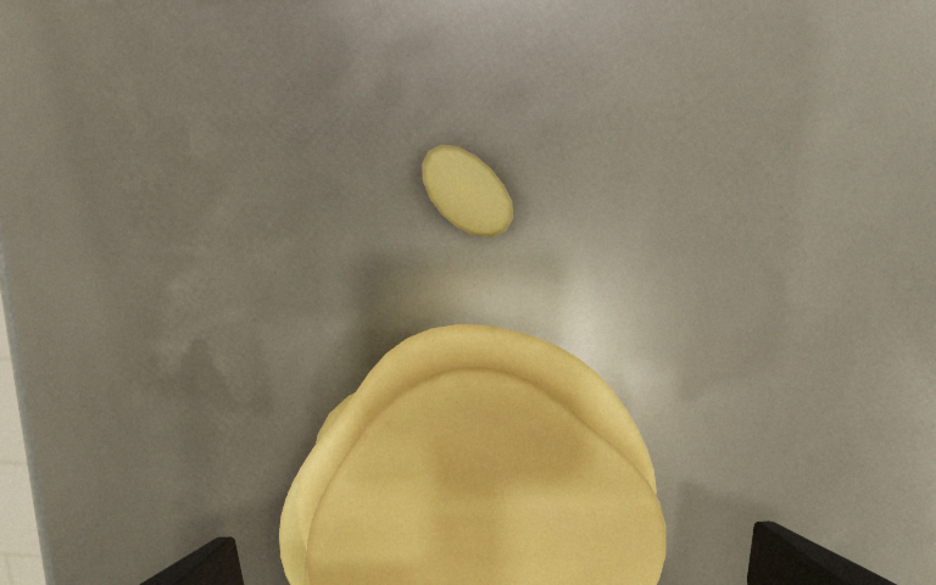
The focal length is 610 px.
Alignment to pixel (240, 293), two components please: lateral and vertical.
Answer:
53 mm to the left and 37 mm up
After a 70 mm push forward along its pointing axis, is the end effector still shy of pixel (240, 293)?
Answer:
no
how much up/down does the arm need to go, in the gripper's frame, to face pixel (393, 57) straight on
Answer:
84 mm up
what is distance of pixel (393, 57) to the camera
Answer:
115 mm
